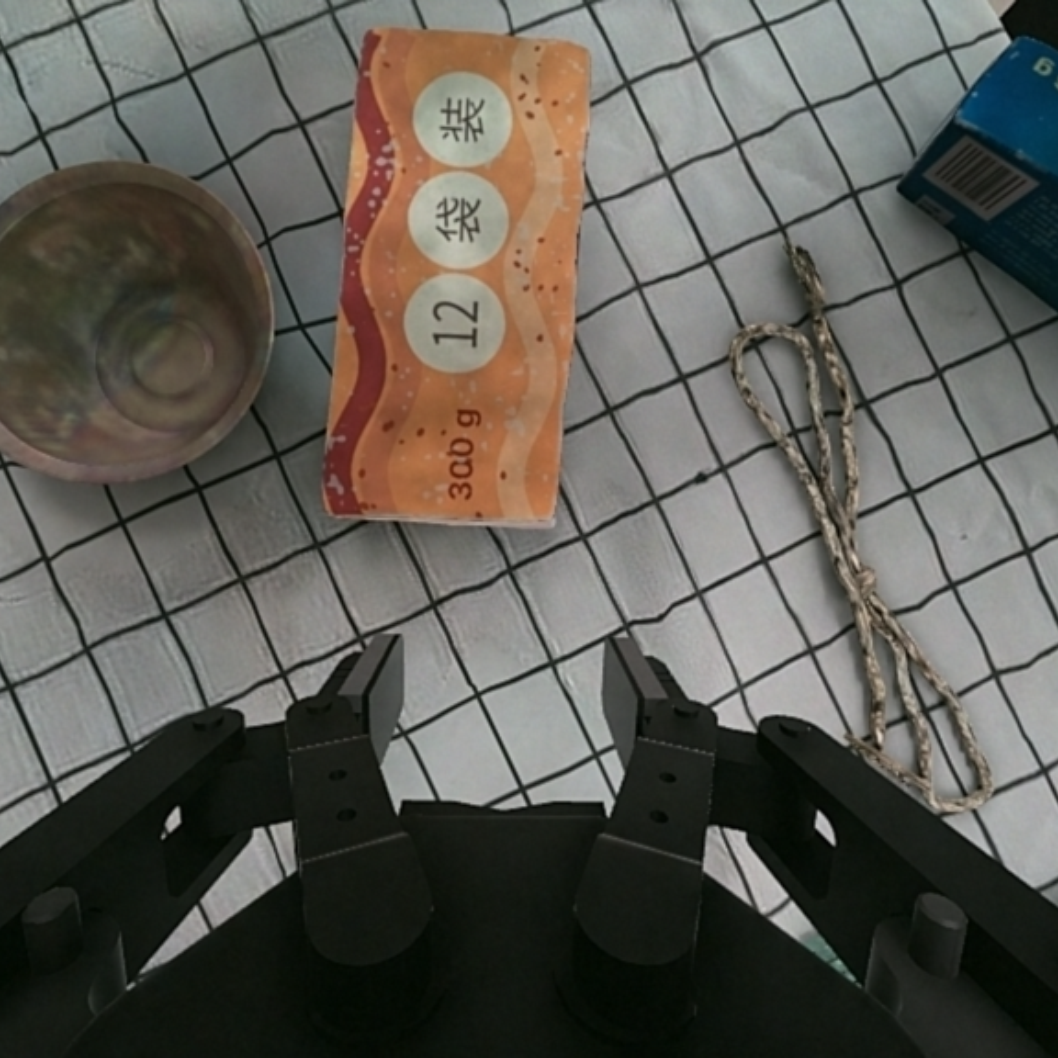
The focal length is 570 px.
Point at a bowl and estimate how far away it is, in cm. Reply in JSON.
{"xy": [123, 333], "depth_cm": 27.2}
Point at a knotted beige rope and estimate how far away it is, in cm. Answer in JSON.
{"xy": [860, 590], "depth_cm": 26.1}
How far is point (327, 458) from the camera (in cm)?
22.2
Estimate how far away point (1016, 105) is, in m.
0.236
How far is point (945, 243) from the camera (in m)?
0.279
